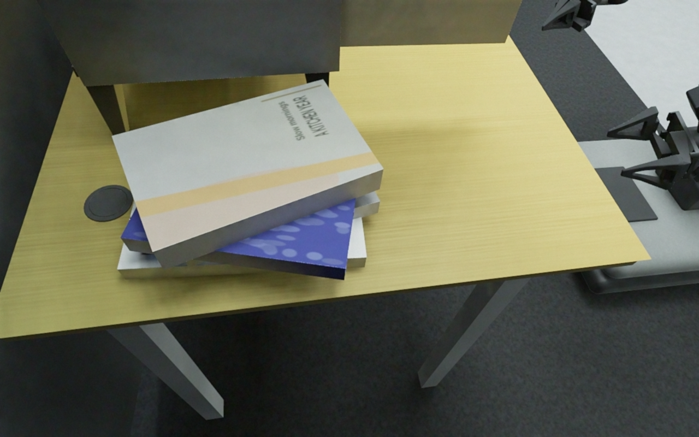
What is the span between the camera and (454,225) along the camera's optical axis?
0.508m

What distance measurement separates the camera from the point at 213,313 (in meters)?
0.447

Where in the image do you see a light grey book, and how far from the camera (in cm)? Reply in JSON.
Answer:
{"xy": [315, 157], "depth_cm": 42.8}

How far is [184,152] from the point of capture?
0.421m

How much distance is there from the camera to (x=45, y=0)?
0.394m

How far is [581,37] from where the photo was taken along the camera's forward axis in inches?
83.03

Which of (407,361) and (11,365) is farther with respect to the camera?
(407,361)

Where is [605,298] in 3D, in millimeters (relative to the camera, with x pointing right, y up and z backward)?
(768, -240, -1287)

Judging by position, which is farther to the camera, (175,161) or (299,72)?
(299,72)

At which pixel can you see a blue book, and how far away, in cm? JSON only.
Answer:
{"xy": [319, 253], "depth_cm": 39.9}

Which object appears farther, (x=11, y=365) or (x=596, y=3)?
(x=596, y=3)

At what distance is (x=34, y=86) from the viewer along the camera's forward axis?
665 millimetres

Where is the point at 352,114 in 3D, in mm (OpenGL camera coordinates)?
(4, 147, -609)

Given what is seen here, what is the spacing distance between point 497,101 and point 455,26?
0.585 feet

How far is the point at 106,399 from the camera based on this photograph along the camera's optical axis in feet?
2.784

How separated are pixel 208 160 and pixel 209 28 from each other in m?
0.140

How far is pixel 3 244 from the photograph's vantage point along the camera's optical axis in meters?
0.525

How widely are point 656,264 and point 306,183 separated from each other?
1.136 m

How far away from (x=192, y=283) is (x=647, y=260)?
46.20 inches
